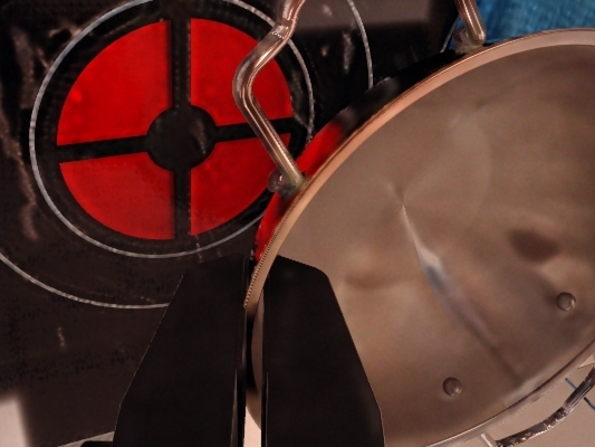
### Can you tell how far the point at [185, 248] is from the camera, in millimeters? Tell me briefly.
The point at [185, 248] lies at roughly 163 millimetres from the camera.

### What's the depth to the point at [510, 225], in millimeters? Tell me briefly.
The z-distance from the camera to the point at [510, 225] is 168 millimetres.

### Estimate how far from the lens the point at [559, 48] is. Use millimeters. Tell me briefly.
The range from the camera to the point at [559, 48] is 122 millimetres.

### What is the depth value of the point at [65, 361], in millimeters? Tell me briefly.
In camera coordinates, the point at [65, 361] has a depth of 167 millimetres.

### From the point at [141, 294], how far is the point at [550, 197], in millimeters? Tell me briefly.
The distance separating the point at [141, 294] and the point at [550, 197] is roughly 98 millimetres.

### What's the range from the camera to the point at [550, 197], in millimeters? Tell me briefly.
From the viewpoint of this photo, the point at [550, 197] is 162 millimetres away.

